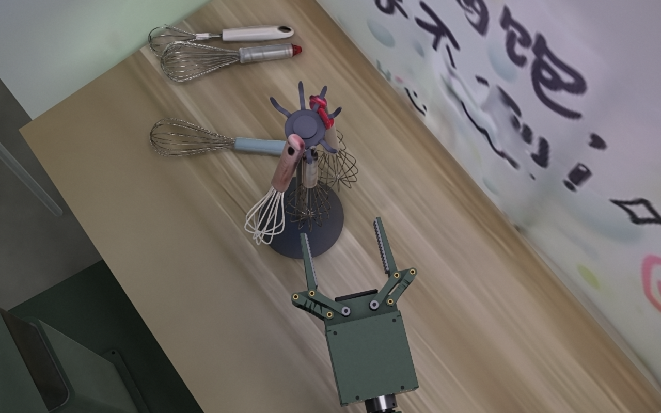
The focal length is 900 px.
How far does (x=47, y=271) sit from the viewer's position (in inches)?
86.35

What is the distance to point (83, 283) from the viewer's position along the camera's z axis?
186.1 cm

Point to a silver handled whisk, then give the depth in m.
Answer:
(272,50), 1.549 m

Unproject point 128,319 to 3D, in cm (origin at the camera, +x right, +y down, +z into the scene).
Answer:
(-41.4, 23.2, 184.1)

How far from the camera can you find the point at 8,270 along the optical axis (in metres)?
2.19

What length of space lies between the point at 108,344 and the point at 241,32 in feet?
2.32

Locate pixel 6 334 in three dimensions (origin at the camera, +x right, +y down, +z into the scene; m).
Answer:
(-0.358, 0.142, 0.993)

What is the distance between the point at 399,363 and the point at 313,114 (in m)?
0.32

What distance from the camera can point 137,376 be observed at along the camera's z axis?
1.81 m

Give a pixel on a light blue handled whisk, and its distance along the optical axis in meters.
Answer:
[249, 146], 1.495 meters

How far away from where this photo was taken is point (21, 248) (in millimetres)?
2209

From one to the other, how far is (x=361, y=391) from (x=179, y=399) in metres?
0.84

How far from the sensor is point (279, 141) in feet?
4.94

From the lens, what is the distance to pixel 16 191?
2251mm

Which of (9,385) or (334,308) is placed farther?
(334,308)

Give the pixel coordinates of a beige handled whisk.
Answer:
(332, 134)

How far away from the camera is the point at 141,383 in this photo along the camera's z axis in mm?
1805

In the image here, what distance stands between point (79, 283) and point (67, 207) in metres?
0.43

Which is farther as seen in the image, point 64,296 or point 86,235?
point 86,235

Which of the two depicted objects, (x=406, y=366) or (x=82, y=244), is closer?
(x=406, y=366)

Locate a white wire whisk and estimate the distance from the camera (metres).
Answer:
[281, 185], 1.143 metres
